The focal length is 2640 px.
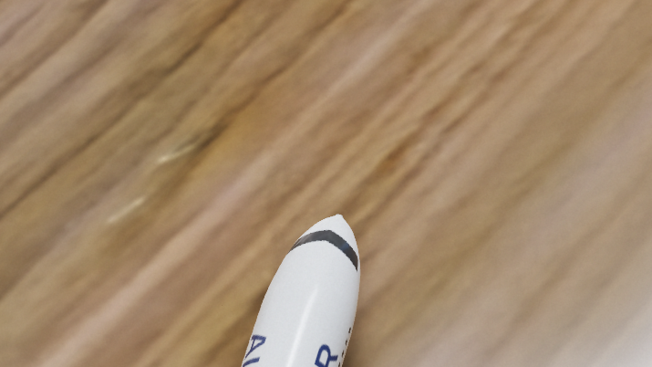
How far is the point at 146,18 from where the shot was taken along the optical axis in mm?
490

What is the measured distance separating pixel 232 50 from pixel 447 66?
4.0cm

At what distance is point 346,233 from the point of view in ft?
1.45

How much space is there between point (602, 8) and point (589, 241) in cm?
5.3

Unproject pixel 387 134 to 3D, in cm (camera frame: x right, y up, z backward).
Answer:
(1.1, 0.9, -47.6)

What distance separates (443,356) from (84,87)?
0.09 metres

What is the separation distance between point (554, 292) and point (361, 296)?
33 millimetres

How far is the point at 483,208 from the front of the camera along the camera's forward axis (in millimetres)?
467

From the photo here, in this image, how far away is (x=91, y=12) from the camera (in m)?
0.49

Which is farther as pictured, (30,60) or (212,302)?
(30,60)

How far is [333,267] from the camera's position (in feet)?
1.42

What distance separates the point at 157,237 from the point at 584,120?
0.08 metres

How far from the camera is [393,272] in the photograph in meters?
0.46

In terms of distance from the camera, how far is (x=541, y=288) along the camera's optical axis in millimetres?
458

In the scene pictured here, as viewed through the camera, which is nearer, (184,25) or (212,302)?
(212,302)

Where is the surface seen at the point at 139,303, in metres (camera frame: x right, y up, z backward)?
(-0.032, -0.021, -0.454)

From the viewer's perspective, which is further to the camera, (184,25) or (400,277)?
(184,25)

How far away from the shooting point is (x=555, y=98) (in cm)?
48.2

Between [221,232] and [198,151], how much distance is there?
0.02 metres

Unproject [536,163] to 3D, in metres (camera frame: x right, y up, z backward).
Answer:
(0.038, 0.004, -0.473)

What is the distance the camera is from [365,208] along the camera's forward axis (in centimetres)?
46.7
